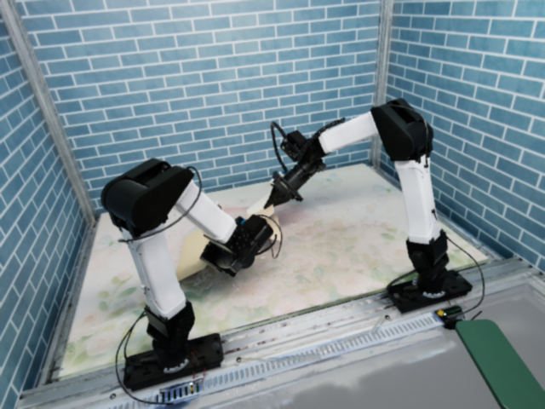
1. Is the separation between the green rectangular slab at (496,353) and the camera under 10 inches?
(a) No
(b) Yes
(a) No
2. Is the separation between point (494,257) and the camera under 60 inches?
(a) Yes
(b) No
(a) Yes
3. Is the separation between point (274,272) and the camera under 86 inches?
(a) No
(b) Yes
(b) Yes
